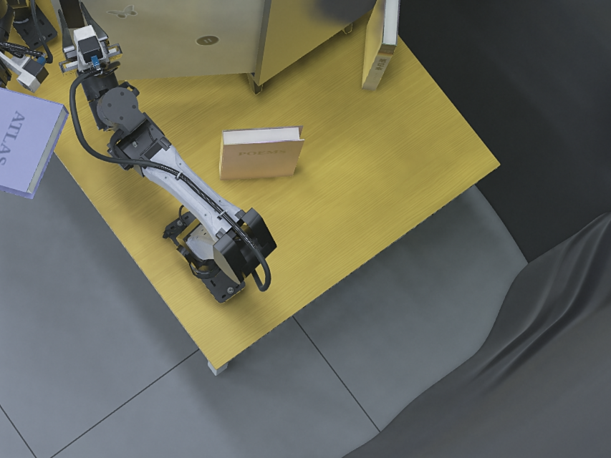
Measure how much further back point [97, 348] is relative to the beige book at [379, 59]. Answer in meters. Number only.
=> 0.69
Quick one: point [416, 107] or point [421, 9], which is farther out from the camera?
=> point [421, 9]
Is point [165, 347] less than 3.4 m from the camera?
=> yes
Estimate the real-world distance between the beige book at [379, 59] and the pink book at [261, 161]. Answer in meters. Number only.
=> 0.32
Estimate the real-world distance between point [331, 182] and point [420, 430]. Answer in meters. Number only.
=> 0.60
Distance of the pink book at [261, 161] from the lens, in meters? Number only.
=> 1.87
